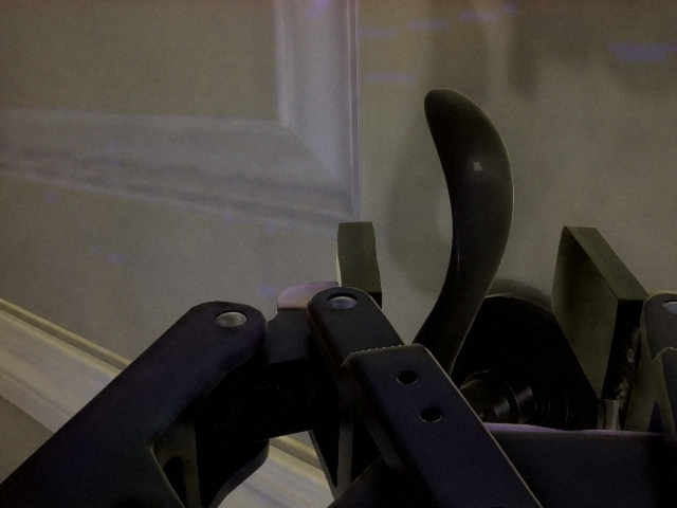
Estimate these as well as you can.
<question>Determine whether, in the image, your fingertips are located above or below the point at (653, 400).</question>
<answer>Above</answer>
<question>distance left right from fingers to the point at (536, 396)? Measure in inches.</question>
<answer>Right by 1.4in</answer>
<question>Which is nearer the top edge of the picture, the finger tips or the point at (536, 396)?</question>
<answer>The finger tips</answer>
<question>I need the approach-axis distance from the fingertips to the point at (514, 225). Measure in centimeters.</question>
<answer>About 6.8cm</answer>
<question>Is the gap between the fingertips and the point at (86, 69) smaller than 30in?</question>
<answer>Yes</answer>
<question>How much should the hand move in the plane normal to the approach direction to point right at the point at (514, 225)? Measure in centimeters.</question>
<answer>Right by 2.9cm, down by 1.8cm</answer>
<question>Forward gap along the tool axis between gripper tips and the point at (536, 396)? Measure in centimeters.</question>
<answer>About 4.3cm</answer>
